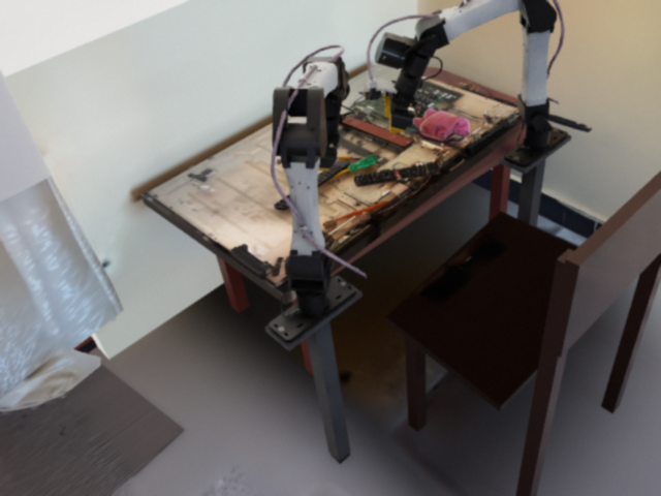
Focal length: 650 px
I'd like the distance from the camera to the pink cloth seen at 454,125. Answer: Close to 1.83 metres.
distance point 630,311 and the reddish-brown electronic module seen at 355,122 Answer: Around 0.92 metres.
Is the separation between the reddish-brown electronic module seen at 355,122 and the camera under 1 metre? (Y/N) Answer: N
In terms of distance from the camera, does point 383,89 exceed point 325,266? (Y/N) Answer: Y
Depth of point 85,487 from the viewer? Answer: Close to 1.77 metres.
